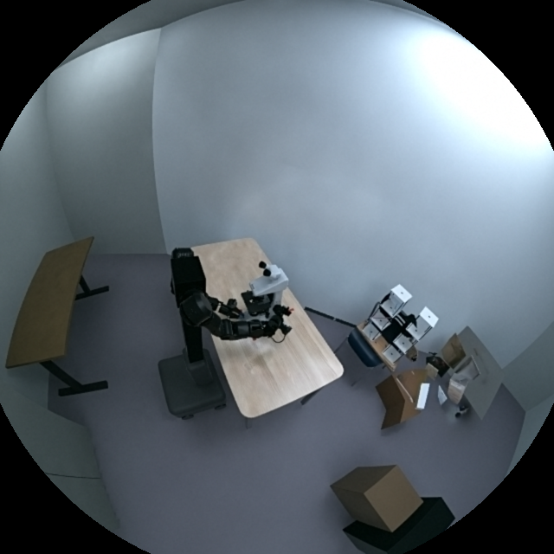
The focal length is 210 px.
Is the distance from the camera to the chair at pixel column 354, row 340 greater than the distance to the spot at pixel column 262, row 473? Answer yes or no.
yes

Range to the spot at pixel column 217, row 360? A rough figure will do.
It's about 6 feet away.

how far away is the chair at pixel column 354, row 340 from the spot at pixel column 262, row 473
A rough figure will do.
Just about 4 feet.

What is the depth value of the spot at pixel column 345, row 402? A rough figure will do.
Its depth is about 5 feet.

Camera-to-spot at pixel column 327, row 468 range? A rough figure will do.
The spot at pixel column 327, row 468 sits about 4 feet away.

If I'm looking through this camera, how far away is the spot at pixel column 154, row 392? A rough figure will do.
About 5 feet from the camera.

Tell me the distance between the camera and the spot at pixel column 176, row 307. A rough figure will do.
Depth: 7 feet.

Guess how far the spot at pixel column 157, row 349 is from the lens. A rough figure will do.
Looks like 6 feet.

